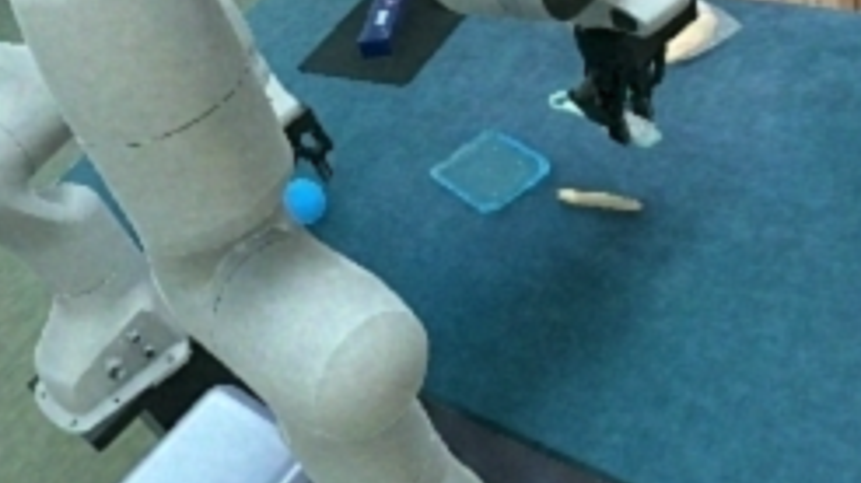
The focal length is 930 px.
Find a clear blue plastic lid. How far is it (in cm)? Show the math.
Position in the image: (509, 173)
Opposite edges: (458, 195), (525, 147)
Span in pixels = √((525 − 458)² + (195 − 147)²) = 82 px
Actual span ≈ 11.5 cm
Depth = focal length × actual span ÷ span in pixels = 930 × 11.5 ÷ 82 = 130.4 cm
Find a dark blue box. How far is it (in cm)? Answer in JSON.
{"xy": [372, 40], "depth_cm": 150.8}
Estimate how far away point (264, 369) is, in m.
0.588
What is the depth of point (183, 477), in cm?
99.3
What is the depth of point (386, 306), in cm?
58.7
